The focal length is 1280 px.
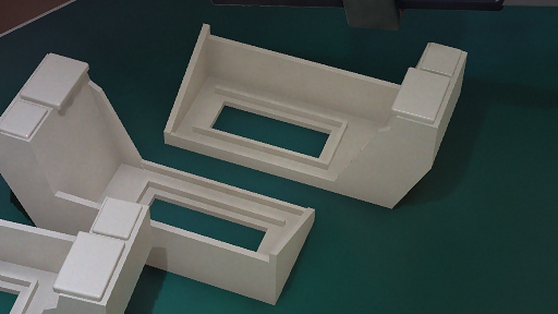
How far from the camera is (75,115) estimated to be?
20.03 inches

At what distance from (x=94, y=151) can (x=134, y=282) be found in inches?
3.16

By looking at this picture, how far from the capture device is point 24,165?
49.3 centimetres

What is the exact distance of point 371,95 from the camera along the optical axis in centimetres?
55.2

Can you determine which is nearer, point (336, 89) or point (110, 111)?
point (110, 111)

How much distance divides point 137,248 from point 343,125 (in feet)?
0.44

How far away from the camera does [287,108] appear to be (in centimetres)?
56.3

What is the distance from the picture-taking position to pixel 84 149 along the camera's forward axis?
51.6 centimetres

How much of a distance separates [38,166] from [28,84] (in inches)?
1.31

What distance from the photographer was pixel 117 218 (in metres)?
0.45

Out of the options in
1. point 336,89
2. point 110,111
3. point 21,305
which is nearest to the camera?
point 21,305

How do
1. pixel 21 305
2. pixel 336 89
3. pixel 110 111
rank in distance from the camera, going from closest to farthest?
1. pixel 21 305
2. pixel 110 111
3. pixel 336 89

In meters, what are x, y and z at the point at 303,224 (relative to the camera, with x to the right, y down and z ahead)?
(0.010, 0.027, 0.508)

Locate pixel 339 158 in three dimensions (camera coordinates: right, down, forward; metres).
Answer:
(0.026, 0.001, 0.547)

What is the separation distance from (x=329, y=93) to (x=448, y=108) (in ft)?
0.23

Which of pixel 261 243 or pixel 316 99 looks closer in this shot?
pixel 261 243

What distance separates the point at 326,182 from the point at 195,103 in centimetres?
7.4

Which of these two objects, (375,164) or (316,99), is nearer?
(375,164)

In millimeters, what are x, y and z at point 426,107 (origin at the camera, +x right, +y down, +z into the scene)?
(57, -19, 494)

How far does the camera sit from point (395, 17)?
0.48 meters

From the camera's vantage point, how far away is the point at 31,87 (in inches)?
19.57

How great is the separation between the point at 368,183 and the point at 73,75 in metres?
0.13

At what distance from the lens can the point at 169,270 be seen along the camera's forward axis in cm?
50.8
